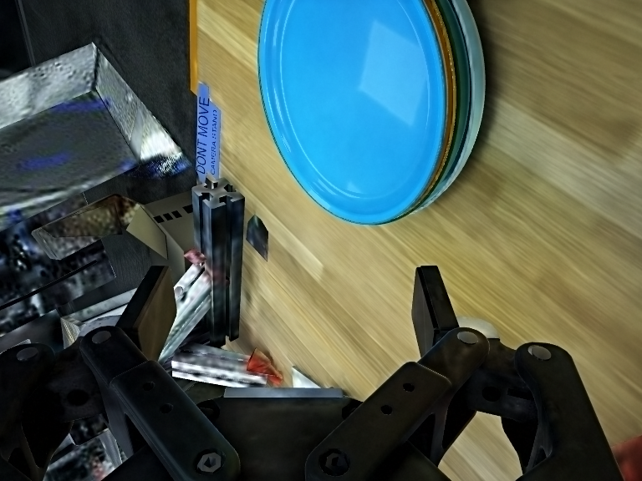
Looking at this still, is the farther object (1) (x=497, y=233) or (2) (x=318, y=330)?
(2) (x=318, y=330)

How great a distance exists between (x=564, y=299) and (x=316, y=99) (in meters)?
0.206

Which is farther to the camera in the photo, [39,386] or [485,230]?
[485,230]

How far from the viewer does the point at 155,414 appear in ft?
0.382

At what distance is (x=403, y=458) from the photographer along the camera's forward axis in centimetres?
11.4

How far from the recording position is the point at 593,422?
0.119 metres

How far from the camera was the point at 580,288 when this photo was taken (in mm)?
300

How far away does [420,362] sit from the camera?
13.7 cm

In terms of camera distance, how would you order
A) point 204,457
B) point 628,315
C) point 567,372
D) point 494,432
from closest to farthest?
point 204,457
point 567,372
point 628,315
point 494,432

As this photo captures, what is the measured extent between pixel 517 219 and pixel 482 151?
1.80 inches

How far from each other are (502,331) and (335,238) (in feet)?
0.568

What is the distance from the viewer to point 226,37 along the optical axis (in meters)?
0.504

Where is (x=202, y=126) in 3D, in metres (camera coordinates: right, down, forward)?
(-0.136, -0.131, 0.607)

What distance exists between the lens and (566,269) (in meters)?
0.303

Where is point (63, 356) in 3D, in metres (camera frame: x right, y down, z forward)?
(-0.072, 0.032, 0.147)

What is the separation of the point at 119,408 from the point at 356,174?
259 mm

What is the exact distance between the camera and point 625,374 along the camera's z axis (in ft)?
0.971
